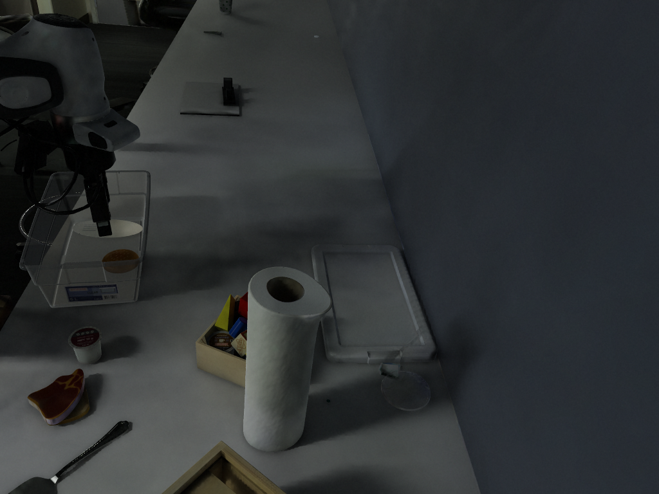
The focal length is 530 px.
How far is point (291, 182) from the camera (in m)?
1.421
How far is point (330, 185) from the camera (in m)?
1.428
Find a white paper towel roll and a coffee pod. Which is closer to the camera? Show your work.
White paper towel roll: at (273, 375), depth ~ 66.9 cm
Coffee pod: at (87, 351), depth ~ 84.6 cm
Compare the depths: 66.9 < 84.6
Closer: white paper towel roll
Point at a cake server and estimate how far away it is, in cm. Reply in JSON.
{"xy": [34, 487], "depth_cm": 69.2}
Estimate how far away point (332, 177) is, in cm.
146.7
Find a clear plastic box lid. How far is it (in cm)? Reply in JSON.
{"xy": [362, 330], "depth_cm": 97.6}
